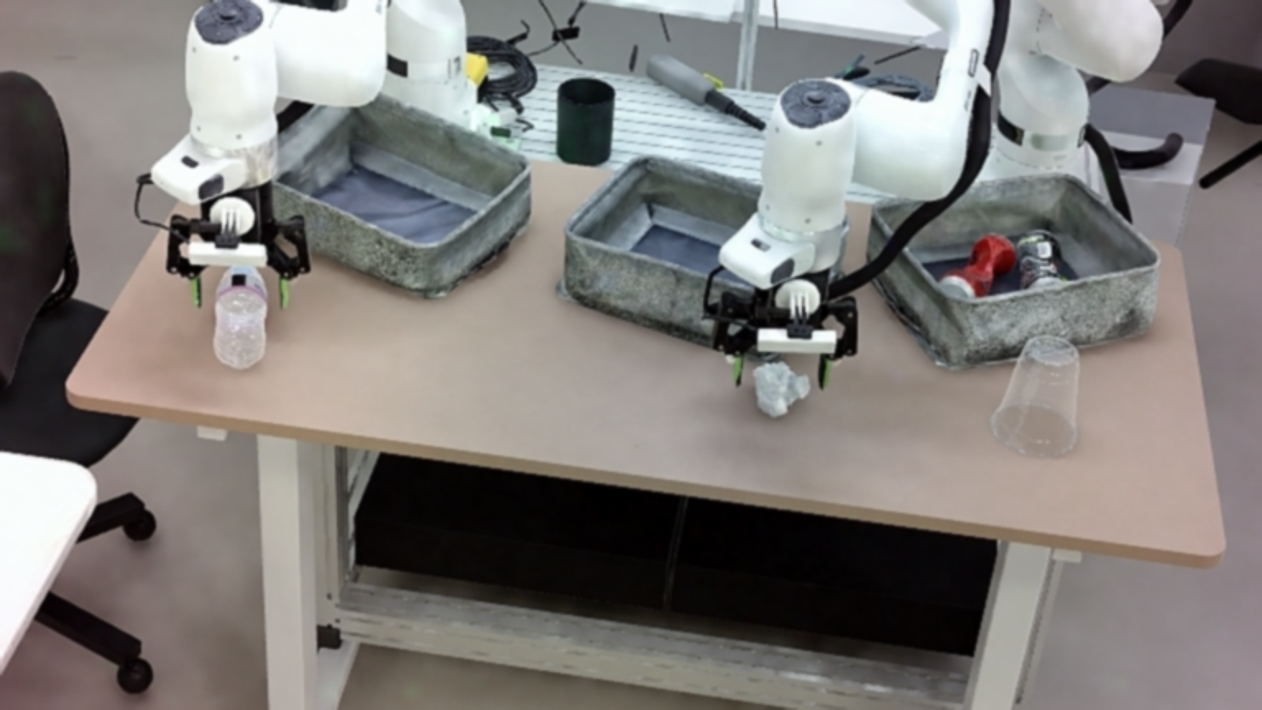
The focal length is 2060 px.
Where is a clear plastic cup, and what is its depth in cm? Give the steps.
Position in the image: (1034, 411)
Edges: (1033, 455), (1036, 337)
Size in pixels = √((1036 - 1033)² + (455 - 337)²) = 118 px
Actual size ≈ 12.5 cm
Depth = focal length · actual size / size in pixels = 2060 · 12.5 / 118 = 218.2 cm
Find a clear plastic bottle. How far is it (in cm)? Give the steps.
Position in the image: (235, 308)
Edges: (216, 317), (265, 317)
Size in pixels = 265 - 216 = 49 px
Actual size ≈ 5.2 cm
Depth = focal length · actual size / size in pixels = 2060 · 5.2 / 49 = 218.6 cm
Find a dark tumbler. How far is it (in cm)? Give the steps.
Position in the image: (592, 101)
Edges: (557, 120), (612, 122)
Size in pixels = √((612 - 557)² + (122 - 120)²) = 55 px
Actual size ≈ 7.7 cm
Depth = focal length · actual size / size in pixels = 2060 · 7.7 / 55 = 288.4 cm
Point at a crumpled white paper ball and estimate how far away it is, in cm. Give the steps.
Position in the image: (768, 382)
Edges: (756, 391), (810, 385)
Size in pixels = √((810 - 756)² + (391 - 385)²) = 54 px
Actual size ≈ 5.8 cm
Depth = focal length · actual size / size in pixels = 2060 · 5.8 / 54 = 221.3 cm
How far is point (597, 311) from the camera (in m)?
2.35
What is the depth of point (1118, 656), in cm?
324.6
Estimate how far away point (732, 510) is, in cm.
304.5
